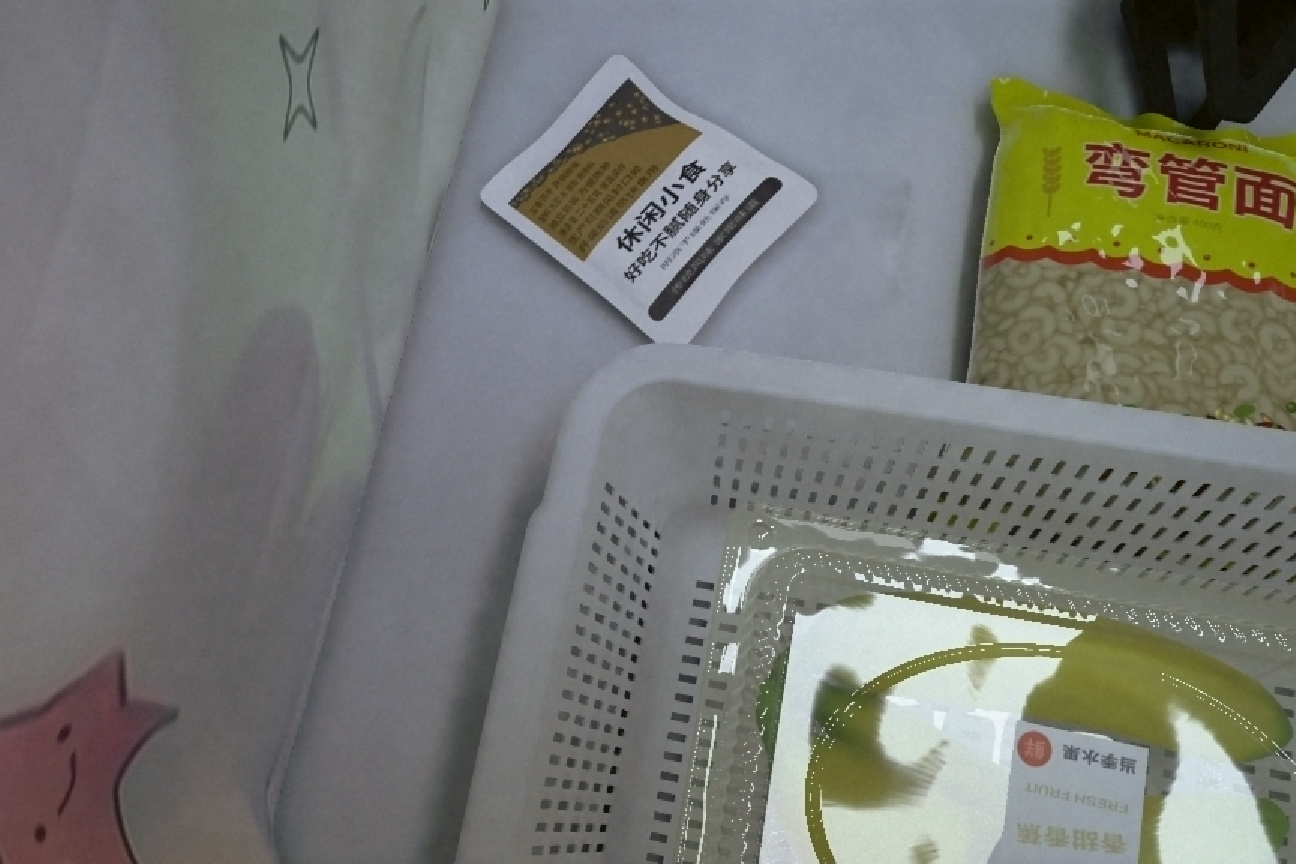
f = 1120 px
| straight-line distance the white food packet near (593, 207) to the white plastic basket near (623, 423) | 0.151 metres. |
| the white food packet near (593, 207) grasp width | 0.115 metres. |
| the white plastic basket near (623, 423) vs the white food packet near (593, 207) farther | The white food packet. |
